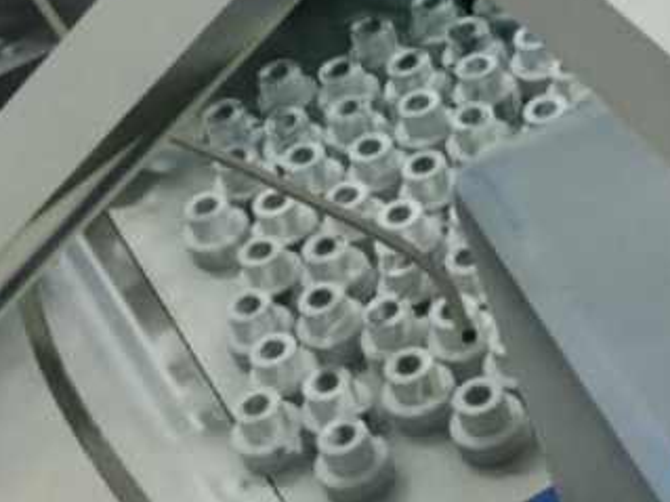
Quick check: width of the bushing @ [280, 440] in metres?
0.029
